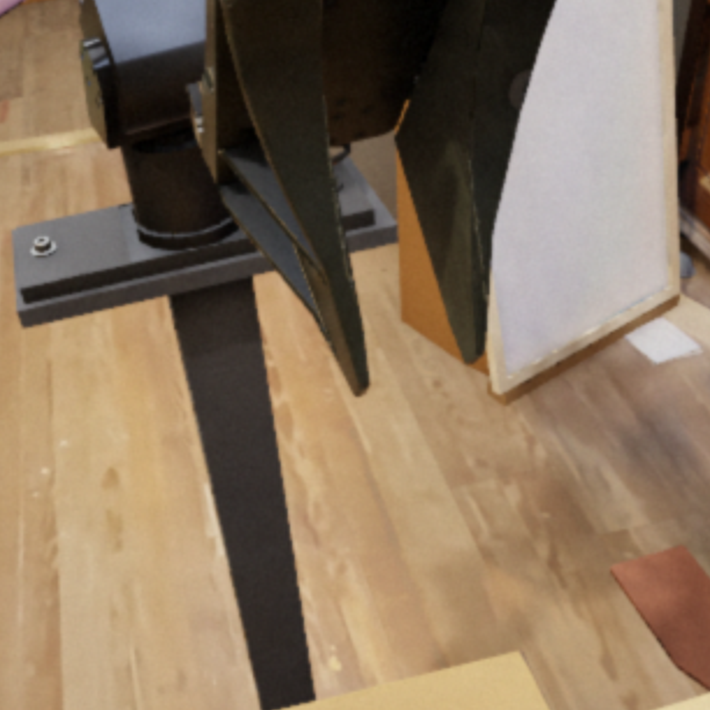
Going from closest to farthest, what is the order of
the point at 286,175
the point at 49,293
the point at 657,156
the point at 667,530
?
the point at 286,175 → the point at 49,293 → the point at 667,530 → the point at 657,156

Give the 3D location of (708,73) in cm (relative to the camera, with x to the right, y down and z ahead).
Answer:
(68.4, -54.5, 193.7)

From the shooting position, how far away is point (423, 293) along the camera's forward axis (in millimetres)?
1924

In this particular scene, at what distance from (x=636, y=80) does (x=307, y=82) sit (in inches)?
65.89

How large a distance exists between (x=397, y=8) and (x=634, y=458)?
5.041 ft

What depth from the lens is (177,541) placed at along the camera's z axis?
1.573 meters

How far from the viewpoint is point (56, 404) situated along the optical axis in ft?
6.184

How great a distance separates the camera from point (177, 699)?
4.358 ft

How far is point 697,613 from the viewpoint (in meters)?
0.925

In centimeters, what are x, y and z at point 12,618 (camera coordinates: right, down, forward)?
(-56.0, 43.0, 145.8)

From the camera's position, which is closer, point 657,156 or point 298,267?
point 298,267

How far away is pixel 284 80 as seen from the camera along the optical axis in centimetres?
21.9

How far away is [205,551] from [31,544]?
1.043 feet

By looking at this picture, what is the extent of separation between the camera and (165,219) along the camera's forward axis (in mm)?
526

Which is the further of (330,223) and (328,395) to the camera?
(328,395)

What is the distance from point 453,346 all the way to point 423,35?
1.667 m

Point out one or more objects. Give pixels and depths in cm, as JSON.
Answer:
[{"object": "reddish foot pedal", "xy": [699, 618], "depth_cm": 92.1}, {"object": "small white paper", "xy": [653, 339], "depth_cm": 193.4}]

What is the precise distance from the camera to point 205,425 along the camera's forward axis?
631 millimetres
